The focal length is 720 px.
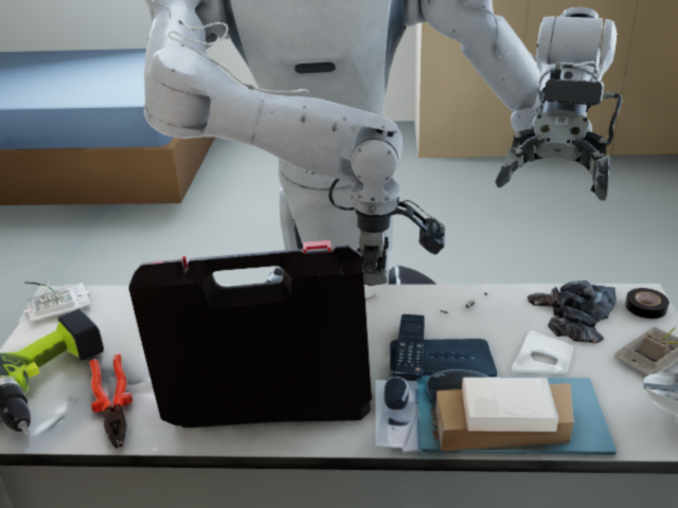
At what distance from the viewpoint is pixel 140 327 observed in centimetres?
94.3

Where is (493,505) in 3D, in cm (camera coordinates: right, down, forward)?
(24.2, 39.5, 112.8)

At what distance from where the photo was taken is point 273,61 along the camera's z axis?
121.6cm

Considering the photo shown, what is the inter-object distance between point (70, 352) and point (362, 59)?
2.352ft

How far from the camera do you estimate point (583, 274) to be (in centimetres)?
278.3

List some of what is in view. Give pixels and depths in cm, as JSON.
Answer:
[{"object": "white cardboard box", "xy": [505, 401], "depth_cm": 100.7}, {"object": "flat blue rectangle", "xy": [593, 433], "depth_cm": 103.7}, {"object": "green cordless drill", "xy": [17, 416], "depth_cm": 105.9}, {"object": "beige switch plate", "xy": [659, 349], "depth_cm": 116.7}]

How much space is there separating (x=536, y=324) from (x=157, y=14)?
848mm

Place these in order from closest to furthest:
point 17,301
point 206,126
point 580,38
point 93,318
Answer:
1. point 580,38
2. point 206,126
3. point 93,318
4. point 17,301

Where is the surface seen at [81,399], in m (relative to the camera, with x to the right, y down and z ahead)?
(-0.414, 0.234, 1.153)

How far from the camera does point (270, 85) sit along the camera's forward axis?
1.27 metres

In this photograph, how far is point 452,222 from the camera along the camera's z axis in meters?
3.18

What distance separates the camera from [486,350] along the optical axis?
1.20 meters

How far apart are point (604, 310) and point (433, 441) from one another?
456 mm

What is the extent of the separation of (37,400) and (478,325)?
751 mm

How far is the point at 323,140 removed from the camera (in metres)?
1.08

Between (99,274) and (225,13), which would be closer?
(225,13)

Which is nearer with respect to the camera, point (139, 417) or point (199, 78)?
point (199, 78)

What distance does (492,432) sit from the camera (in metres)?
1.00
